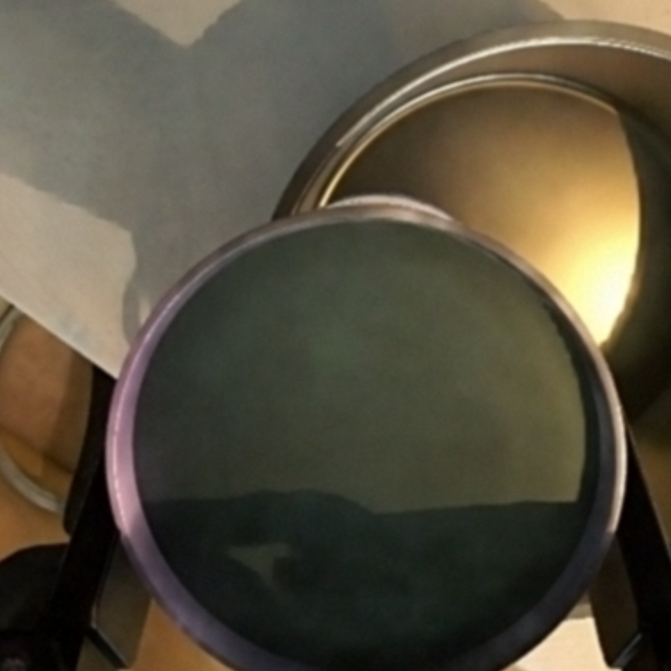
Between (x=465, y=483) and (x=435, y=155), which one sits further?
(x=435, y=155)

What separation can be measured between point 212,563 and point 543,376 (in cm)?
5.7

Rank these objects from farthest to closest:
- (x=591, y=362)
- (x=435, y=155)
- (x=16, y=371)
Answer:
(x=16, y=371), (x=435, y=155), (x=591, y=362)

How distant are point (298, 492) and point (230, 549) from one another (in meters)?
0.014

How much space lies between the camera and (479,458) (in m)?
0.098

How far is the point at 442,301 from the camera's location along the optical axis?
0.304ft

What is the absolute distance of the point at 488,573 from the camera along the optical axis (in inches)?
4.01

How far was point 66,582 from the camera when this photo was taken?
9.6 centimetres

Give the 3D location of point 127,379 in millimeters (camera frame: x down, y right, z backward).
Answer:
(6, -29, -95)

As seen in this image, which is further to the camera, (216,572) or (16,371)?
(16,371)

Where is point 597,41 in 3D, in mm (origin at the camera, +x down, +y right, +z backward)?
(-95, 85, -192)

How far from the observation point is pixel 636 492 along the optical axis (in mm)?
98

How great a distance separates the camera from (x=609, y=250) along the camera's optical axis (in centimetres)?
29.4

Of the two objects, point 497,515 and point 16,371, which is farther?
point 16,371

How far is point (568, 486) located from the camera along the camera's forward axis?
98 mm

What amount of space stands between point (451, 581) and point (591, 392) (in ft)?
0.117

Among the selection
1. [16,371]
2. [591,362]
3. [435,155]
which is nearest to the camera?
[591,362]

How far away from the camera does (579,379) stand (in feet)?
0.307

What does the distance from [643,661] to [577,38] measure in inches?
6.90

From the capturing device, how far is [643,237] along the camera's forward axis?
0.292 m

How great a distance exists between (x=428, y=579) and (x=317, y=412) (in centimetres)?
3.1

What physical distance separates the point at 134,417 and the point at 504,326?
0.057 meters

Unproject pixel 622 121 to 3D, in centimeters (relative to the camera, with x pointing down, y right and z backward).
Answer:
(-9.9, 13.2, -27.6)
